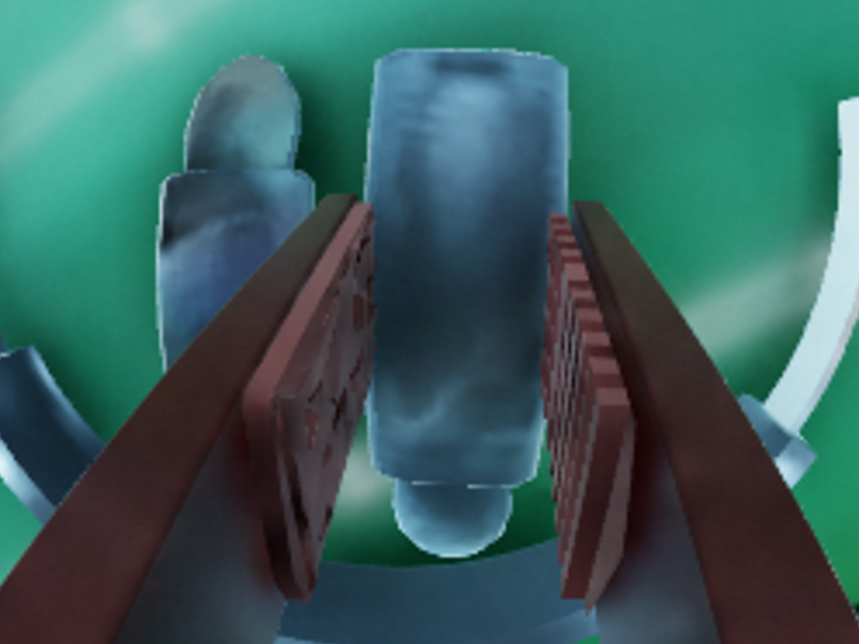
1. How wide is the curved band located at (452, 472), so I know how far to open the claw?
21 millimetres.
2. Give me the range from the camera to the curved band located at (452, 472).
87 millimetres.
